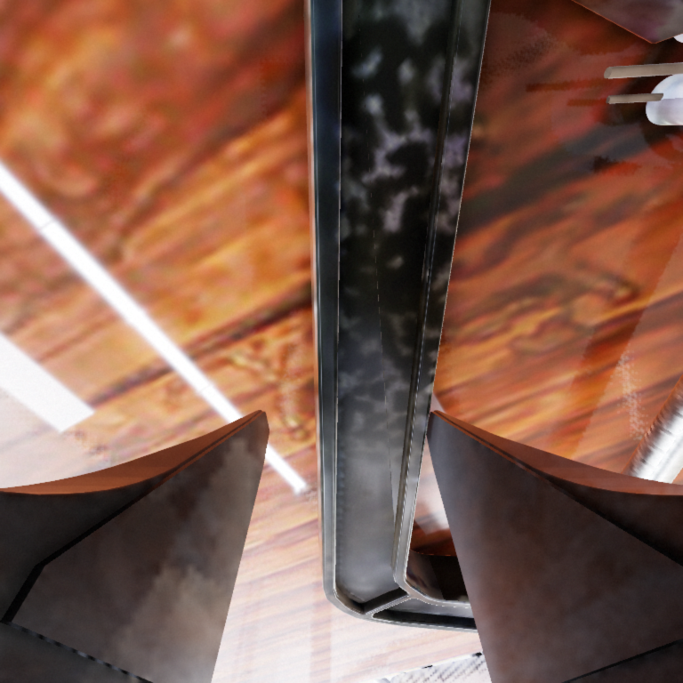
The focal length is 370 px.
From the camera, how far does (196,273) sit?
0.381 feet

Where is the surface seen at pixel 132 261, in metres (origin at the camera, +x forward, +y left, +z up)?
(0.114, 0.065, 0.025)

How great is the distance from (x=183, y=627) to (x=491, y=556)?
62 millimetres

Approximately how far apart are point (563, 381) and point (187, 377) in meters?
0.142

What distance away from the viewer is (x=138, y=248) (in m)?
0.112

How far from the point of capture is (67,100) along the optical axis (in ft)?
0.304

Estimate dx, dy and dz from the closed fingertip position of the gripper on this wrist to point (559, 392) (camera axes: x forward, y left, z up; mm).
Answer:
(15, -82, 7)

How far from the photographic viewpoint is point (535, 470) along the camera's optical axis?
62 mm

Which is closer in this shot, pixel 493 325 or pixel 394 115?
pixel 394 115

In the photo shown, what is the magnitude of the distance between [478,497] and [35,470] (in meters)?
0.184

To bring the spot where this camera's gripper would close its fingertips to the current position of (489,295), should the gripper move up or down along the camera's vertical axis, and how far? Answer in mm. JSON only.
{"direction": "up", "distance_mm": 42}

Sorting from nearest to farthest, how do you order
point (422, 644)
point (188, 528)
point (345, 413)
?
point (188, 528) < point (345, 413) < point (422, 644)

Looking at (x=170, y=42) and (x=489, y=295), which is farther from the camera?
(x=489, y=295)

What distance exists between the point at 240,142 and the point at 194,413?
100mm

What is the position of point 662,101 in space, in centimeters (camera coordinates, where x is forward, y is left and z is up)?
(8.5, -7.4, 5.5)

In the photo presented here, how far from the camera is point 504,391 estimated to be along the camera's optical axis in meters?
0.141

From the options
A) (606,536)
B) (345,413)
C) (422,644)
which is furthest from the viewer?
(422,644)

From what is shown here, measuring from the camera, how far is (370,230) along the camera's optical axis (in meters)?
0.090

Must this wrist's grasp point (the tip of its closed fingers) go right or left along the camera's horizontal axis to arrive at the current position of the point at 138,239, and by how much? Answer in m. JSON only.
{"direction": "left", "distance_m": 0.063}

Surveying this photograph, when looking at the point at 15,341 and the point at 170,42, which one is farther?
the point at 15,341

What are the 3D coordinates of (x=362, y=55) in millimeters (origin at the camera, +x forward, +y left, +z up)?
(73, -4, 57)

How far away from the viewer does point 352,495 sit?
0.141 m

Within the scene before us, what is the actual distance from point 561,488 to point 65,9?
140 mm

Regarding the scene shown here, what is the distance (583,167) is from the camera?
0.334 ft

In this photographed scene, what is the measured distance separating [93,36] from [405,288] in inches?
3.77

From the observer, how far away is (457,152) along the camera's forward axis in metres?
0.078

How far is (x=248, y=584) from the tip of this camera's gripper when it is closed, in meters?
0.151
